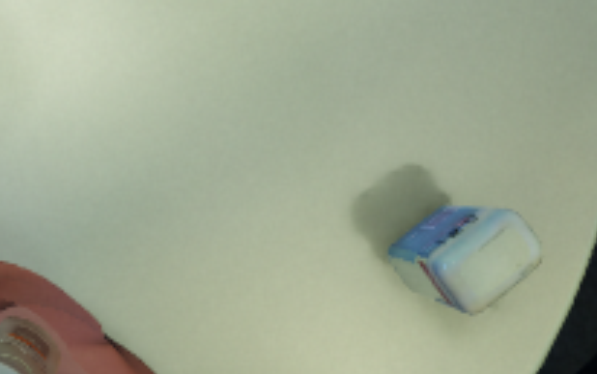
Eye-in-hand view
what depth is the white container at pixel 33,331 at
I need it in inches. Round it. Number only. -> 18
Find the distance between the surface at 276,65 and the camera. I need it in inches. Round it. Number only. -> 20
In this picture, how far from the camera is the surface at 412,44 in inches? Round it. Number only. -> 21
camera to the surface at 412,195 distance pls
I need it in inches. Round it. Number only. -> 21
